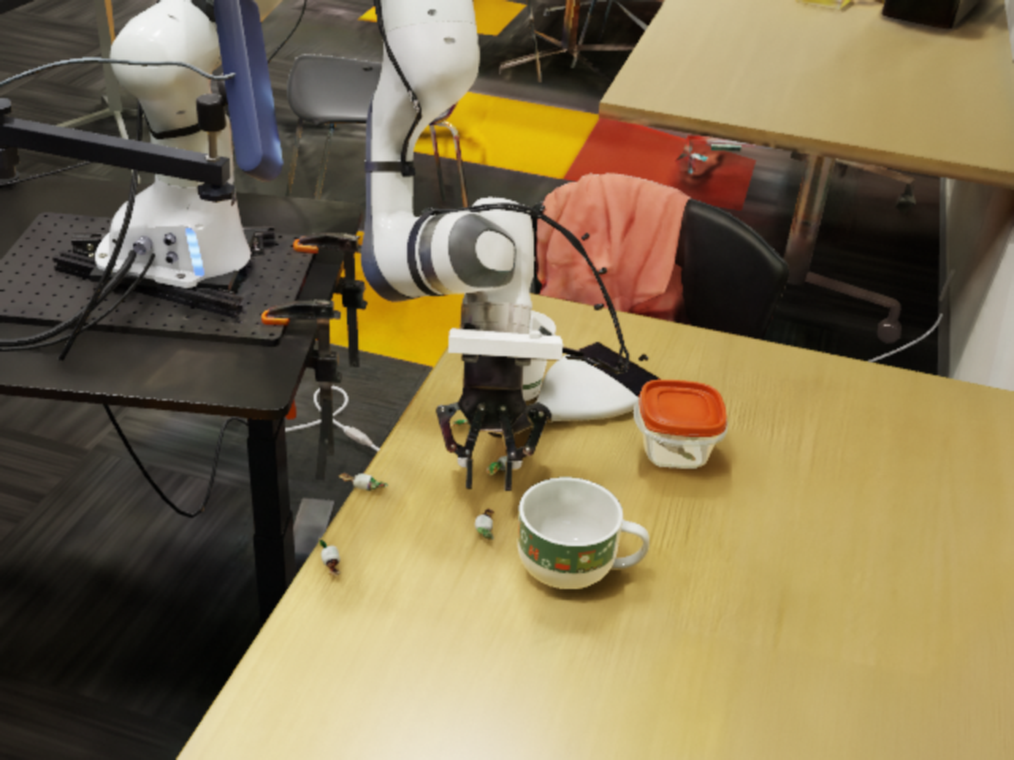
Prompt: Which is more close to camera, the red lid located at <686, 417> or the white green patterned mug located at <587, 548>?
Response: The white green patterned mug.

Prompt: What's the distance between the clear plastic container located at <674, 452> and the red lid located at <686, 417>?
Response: 0.05 m.

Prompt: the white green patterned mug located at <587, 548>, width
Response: 0.15 m.

